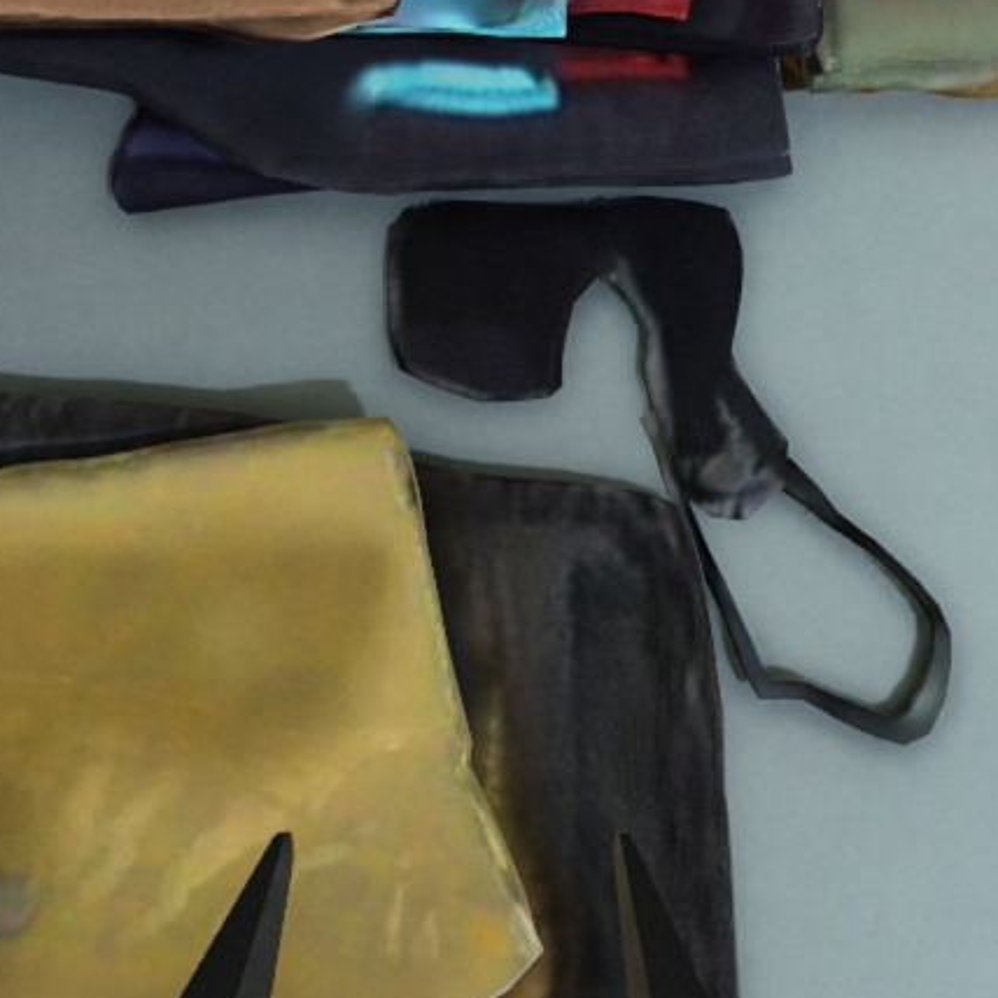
what's the side-to-side gap from the fingers to the navy folded garment located at (178, 159)
(Unit: centimetres) Answer: 8 cm to the left
Along the tool's pointing axis, how far past the tip is the navy folded garment located at (178, 159) (centimetres)? Answer: approximately 17 cm
In which direction and by how much should the end effector translate sideways to align with the spot at (738, 966) (centimetres)? Answer: 7 cm to the right
Find: distance between gripper tips and the black bra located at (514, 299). (Unit: centimetres) Answer: approximately 15 cm
How far does the camera sit from the spot at (738, 966) (centimetres)? Answer: approximately 19 cm
